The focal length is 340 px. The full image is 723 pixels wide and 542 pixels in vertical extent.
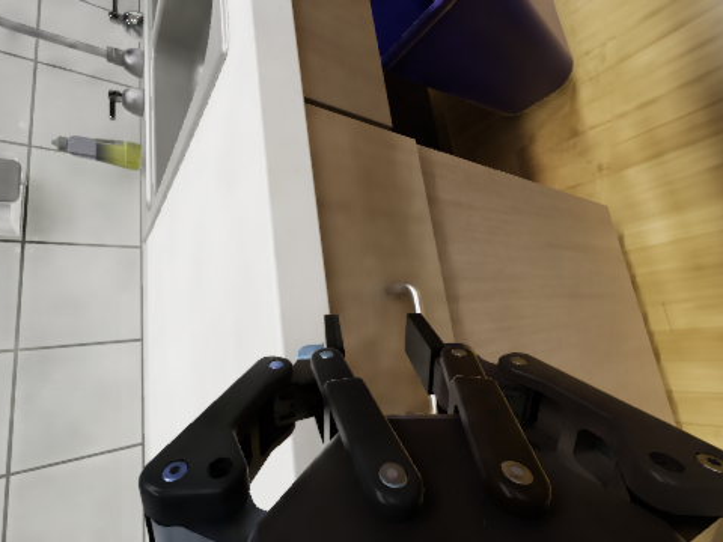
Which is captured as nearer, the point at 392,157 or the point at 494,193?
the point at 392,157

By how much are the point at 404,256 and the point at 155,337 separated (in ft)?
1.509

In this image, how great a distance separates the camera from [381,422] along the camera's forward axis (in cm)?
8.6

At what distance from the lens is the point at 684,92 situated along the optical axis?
756 mm

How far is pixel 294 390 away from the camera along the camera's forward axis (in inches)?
4.50

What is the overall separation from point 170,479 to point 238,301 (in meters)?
0.186

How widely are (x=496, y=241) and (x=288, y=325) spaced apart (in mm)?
328

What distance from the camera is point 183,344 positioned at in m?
0.383

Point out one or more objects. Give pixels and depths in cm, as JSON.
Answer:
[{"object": "yellow soap bottle", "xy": [98, 151], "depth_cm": 63.6}]

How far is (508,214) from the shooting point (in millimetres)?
485

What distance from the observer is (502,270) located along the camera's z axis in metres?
0.440

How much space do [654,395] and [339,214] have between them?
677 millimetres

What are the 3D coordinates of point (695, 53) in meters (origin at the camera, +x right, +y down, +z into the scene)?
(0.619, -0.412, 0.746)

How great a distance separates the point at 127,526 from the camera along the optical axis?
577mm

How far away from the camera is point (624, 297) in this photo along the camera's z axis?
27.00 inches

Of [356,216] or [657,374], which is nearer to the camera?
[356,216]

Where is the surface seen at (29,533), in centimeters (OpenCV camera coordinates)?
(-54.5, 43.2, 49.0)

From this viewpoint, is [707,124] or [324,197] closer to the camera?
[324,197]
